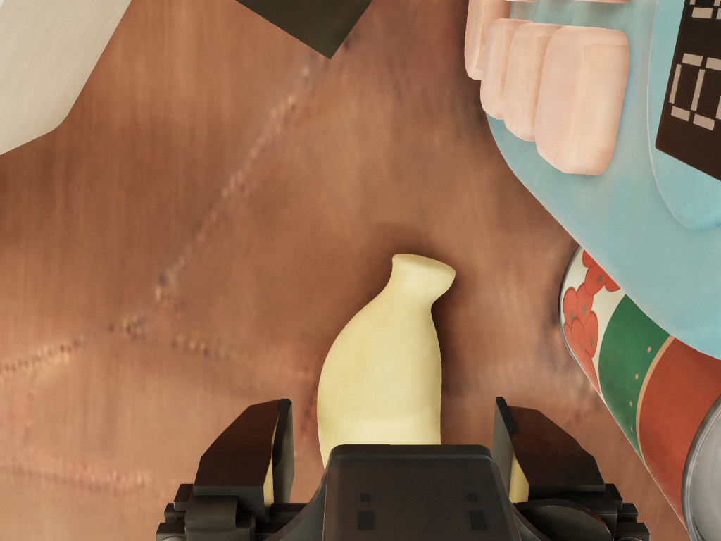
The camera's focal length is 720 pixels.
Operator: Estimate depth: the yellow toy banana near [362, 404]. A rough figure will do.
Robot: 19 cm
Operator: Report the depth value at the surface at [103, 44]. A rough figure will do.
Robot: 18 cm
Operator: the surface at [628, 142] or the surface at [117, 229] nearer to camera
Robot: the surface at [628, 142]
Operator: Tell me the distance between the camera and the surface at [583, 223]. A rough figure will do.
Robot: 10 cm
Operator: Straight-line distance, the yellow toy banana near [362, 404] to the surface at [53, 320]? A rough figure will do.
Robot: 9 cm
